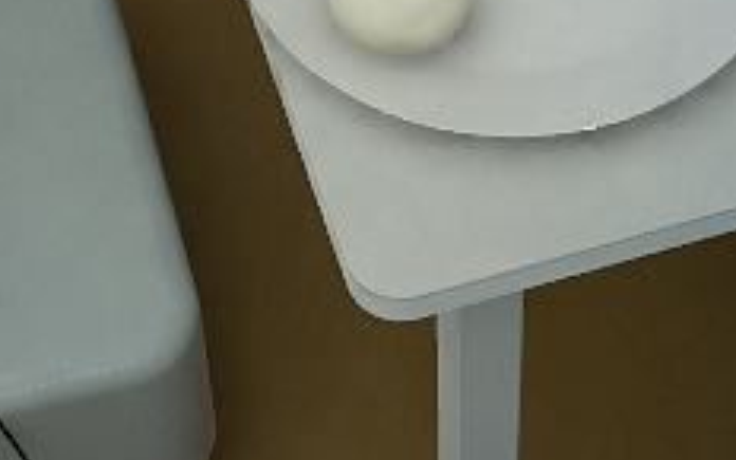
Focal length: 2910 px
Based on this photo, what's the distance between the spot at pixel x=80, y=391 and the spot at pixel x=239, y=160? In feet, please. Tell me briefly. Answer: 1.4 ft or so.
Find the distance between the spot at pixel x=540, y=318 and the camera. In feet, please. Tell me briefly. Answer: 7.8 ft or so.
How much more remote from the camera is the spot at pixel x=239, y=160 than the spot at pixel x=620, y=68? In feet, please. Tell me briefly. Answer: Just about 2.9 ft.
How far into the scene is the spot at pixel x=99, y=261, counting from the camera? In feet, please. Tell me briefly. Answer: Looks like 6.9 ft.
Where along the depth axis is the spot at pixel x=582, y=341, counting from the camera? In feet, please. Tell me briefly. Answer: Around 7.7 ft.
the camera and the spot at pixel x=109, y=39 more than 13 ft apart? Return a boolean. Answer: False
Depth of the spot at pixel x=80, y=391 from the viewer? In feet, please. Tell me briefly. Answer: That's 6.8 ft.
